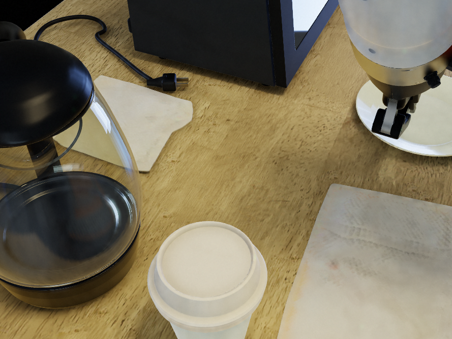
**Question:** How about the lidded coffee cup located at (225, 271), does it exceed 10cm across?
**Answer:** no

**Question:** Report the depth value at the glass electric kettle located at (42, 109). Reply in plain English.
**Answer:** The depth is 41.3cm.

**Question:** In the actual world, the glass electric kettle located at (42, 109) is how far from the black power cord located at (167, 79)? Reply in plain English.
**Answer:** 36.9cm

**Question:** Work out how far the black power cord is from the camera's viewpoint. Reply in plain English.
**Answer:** Its depth is about 77.0cm.

